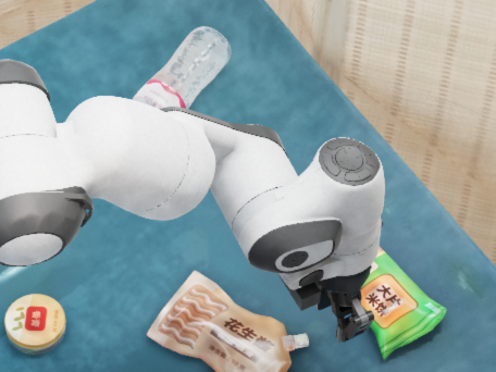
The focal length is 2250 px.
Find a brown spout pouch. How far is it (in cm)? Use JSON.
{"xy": [249, 343], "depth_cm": 283.8}
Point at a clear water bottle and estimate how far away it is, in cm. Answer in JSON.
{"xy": [178, 77], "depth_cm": 303.6}
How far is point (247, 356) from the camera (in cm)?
283.0
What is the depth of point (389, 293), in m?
2.856
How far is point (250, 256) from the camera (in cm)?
252.8
